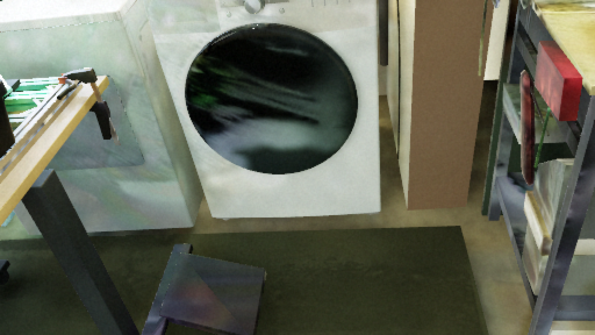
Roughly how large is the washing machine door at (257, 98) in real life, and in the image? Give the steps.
True span ≈ 55.5 cm
Edges: (185, 98), (357, 98)
Span in the image = 357 - 185 = 172 px
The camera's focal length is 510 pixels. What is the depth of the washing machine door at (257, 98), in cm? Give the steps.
Depth = focal length · true span / span in the image = 510 · 55.5 / 172 = 164.6 cm
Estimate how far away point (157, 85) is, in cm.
182.2
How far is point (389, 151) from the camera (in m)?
2.366
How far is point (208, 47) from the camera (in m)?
1.534
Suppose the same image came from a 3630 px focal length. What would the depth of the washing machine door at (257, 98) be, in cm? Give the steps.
Depth = focal length · true span / span in the image = 3630 · 55.5 / 172 = 1171.3 cm
